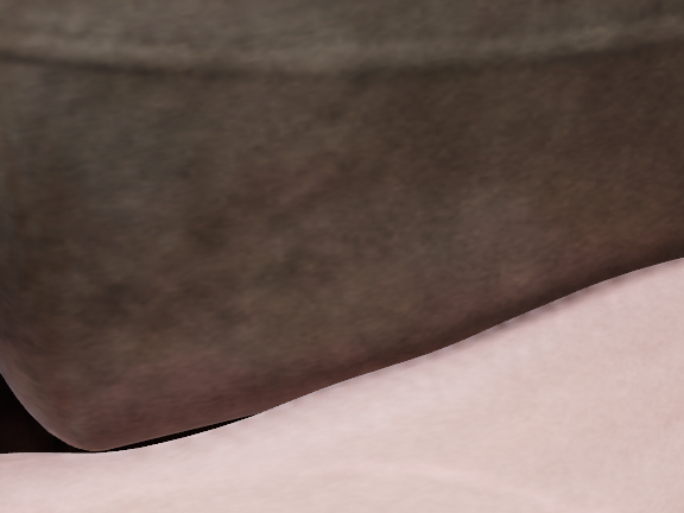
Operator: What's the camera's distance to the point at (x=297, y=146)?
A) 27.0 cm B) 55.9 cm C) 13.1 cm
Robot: A) 27.0 cm
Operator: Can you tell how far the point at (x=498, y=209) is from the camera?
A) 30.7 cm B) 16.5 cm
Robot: A) 30.7 cm
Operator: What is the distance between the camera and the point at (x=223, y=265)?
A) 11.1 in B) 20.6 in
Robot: A) 11.1 in
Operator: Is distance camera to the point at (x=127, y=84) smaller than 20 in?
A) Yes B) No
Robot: A) Yes
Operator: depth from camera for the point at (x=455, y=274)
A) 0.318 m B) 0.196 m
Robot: A) 0.318 m
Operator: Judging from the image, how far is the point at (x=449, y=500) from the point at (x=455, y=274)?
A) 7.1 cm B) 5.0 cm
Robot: A) 7.1 cm
